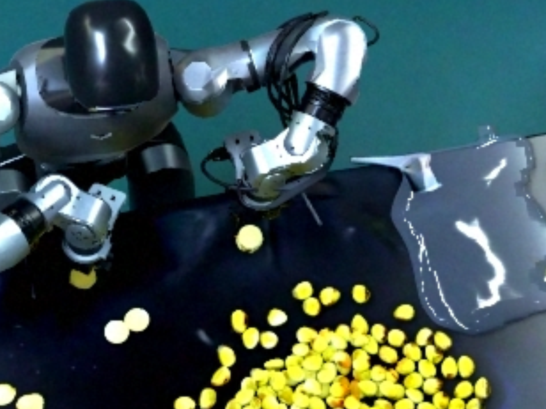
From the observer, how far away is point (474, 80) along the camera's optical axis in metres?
4.012

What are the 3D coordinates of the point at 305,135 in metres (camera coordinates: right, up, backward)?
(0.041, 0.087, -2.744)

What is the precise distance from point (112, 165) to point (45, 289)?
0.221m

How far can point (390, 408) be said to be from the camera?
9.628 feet

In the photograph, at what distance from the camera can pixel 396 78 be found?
3.999 m

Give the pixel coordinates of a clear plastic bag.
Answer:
(463,248)

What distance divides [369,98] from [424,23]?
19.1 cm

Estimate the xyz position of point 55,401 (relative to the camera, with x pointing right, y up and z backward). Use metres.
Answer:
(-0.289, -0.262, -2.910)

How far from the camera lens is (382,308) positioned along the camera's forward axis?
300.5cm

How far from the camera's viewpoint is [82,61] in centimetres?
255.8

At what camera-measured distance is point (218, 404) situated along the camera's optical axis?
292.9cm

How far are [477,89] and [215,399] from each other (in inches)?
49.84

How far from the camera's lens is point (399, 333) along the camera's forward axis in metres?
2.977

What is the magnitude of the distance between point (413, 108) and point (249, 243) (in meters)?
1.038

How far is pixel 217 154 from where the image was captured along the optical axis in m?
2.866
